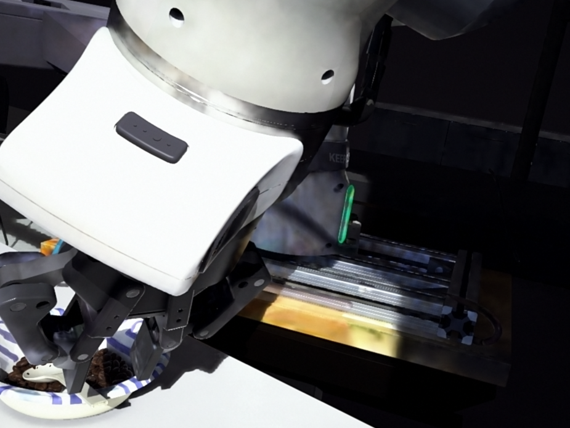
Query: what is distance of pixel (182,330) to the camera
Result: I'd estimate 12.7 inches.
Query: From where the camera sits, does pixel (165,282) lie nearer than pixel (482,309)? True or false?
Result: True
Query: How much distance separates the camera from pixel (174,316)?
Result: Roughly 11.8 inches.
